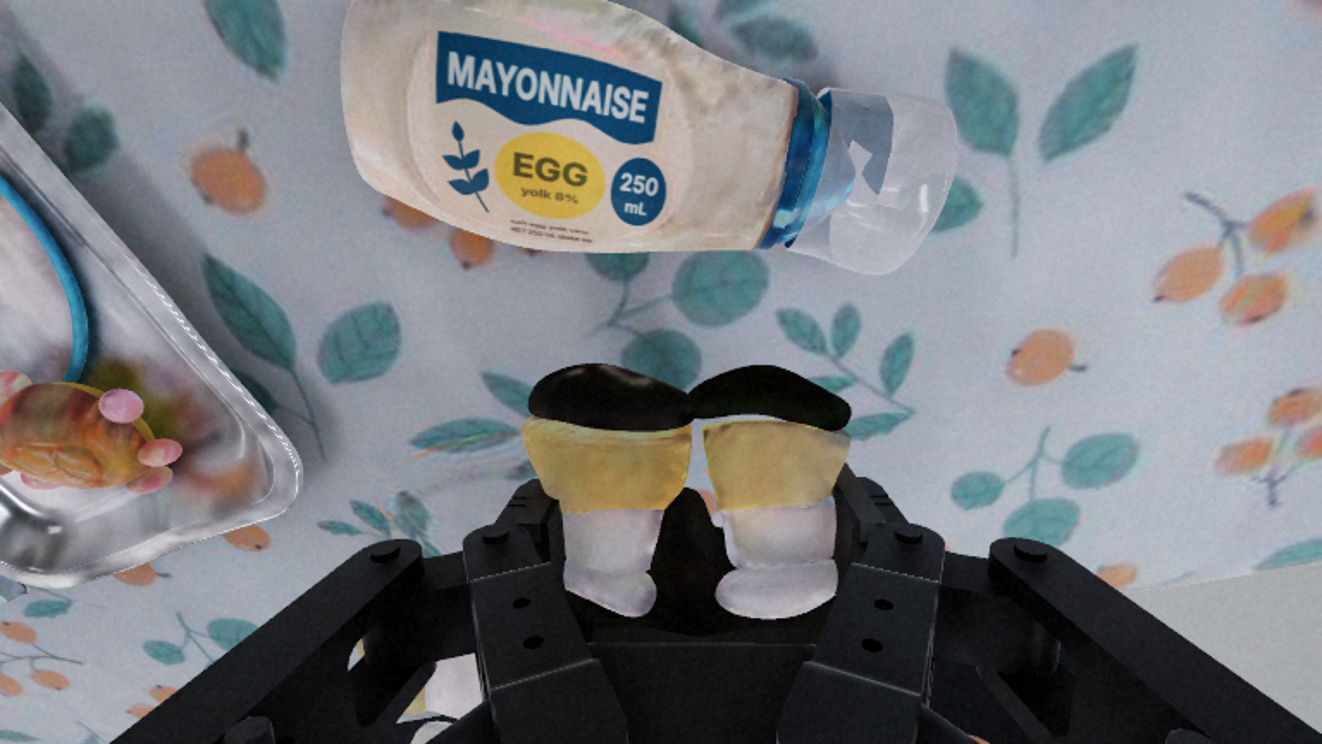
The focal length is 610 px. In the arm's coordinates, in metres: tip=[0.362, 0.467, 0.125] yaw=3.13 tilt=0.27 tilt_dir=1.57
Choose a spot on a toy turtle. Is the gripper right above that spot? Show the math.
Toy turtle: at (112, 441)
Going straight down, the gripper lands at: (693, 336)
Offset right in the picture: about -0.229 m
Offset up in the picture: about -0.030 m
Picture right, in the arm's axes = (cos(yaw), sin(yaw)) = (cos(3.13), sin(3.13)) = (-1.000, 0.012)
Picture up, in the arm's axes = (-sin(yaw), cos(yaw)) = (-0.012, -1.000)
Move = offset right * picture right + offset up * picture up = -0.229 * (-1.000, 0.012) + (-0.030) * (-0.012, -1.000) = (0.229, 0.027) m
Target = tip + move = (0.362, 0.467) + (0.229, 0.027) = (0.591, 0.494) m
Distance to move = sqrt(0.229^2 + 0.027^2) = 0.231 m
Lined up (within 0.02 m)? 0.231 >= 0.02, so no
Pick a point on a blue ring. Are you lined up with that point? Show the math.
Blue ring: at (61, 267)
Going straight down, the gripper lands at: (693, 336)
Offset right in the picture: about -0.231 m
Offset up in the picture: about 0.035 m
Picture right, in the arm's axes = (cos(yaw), sin(yaw)) = (cos(3.13), sin(3.13)) = (-1.000, 0.012)
Picture up, in the arm's axes = (-sin(yaw), cos(yaw)) = (-0.012, -1.000)
Move = offset right * picture right + offset up * picture up = -0.231 * (-1.000, 0.012) + 0.035 * (-0.012, -1.000) = (0.231, -0.038) m
Target = tip + move = (0.362, 0.467) + (0.231, -0.038) = (0.593, 0.429) m
Distance to move = sqrt(0.231^2 + (-0.038)^2) = 0.234 m
Lined up (within 0.02 m)? 0.234 >= 0.02, so no
